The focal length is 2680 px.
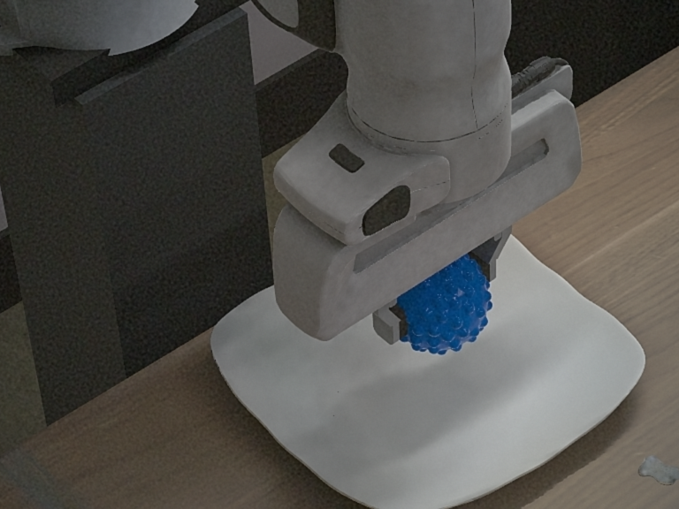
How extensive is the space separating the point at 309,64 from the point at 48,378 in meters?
0.95

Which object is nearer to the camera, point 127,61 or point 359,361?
point 359,361

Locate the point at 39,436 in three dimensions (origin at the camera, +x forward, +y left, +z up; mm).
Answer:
(1572, 176, -107)

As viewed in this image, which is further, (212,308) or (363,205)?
(212,308)

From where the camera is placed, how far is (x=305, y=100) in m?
3.02

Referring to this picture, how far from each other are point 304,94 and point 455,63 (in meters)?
1.65

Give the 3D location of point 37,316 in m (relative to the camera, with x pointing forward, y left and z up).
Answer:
(2.060, 0.232, -0.048)

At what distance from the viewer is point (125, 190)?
1.86 meters

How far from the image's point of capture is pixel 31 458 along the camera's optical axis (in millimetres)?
1561

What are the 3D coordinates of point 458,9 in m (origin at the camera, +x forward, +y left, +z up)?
(1.342, -0.060, 0.123)

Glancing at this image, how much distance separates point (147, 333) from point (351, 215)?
0.59 m

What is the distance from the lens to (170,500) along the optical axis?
1532 mm

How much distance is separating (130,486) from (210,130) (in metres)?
0.41

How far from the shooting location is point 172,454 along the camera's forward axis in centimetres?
155.7

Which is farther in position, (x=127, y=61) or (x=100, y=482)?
(x=127, y=61)

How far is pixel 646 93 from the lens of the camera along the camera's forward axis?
5.776ft

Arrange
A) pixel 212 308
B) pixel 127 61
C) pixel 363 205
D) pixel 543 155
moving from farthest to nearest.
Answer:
1. pixel 212 308
2. pixel 127 61
3. pixel 543 155
4. pixel 363 205

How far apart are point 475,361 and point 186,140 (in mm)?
370

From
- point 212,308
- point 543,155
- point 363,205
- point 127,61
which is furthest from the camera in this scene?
point 212,308

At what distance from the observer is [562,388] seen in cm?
156.2

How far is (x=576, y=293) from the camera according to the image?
5.278ft

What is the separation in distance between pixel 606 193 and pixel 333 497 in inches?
11.72

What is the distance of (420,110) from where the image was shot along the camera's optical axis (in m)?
1.39
